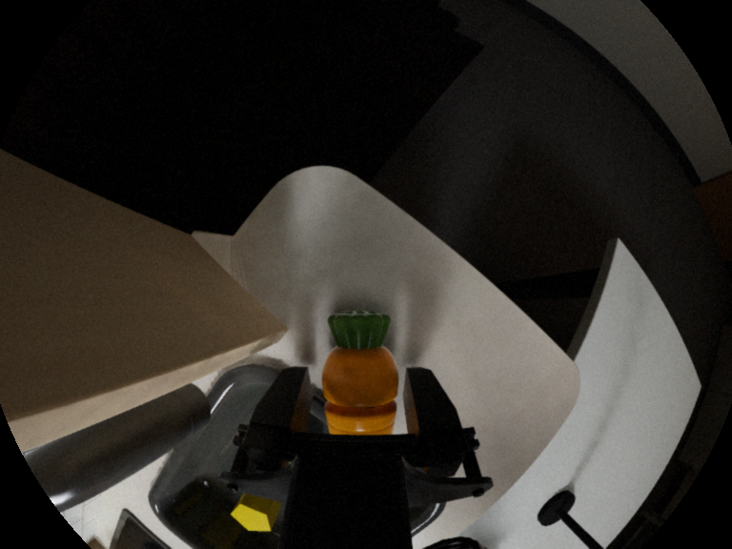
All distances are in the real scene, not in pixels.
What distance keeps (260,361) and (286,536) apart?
0.12 metres

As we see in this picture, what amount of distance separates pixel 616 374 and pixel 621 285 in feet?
0.43

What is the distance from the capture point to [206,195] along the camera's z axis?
72.8 cm

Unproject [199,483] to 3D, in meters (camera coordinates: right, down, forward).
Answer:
(-0.178, 0.224, 0.184)

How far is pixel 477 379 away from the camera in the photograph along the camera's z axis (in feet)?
0.47

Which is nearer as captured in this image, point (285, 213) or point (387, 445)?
point (387, 445)

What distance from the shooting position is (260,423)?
0.09 meters

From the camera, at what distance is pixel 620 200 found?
29.51 inches

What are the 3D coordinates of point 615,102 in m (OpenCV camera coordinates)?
(1.429, -0.987, 0.814)

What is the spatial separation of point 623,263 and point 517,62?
1134 millimetres

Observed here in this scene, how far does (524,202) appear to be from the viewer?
29.05 inches

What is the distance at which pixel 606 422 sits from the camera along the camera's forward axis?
0.25 metres

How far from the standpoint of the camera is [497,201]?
736mm

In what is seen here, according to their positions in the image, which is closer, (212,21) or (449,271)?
(449,271)

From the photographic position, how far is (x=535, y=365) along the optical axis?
0.477 feet

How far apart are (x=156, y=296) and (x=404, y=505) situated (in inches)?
3.45

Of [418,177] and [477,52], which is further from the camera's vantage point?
[477,52]
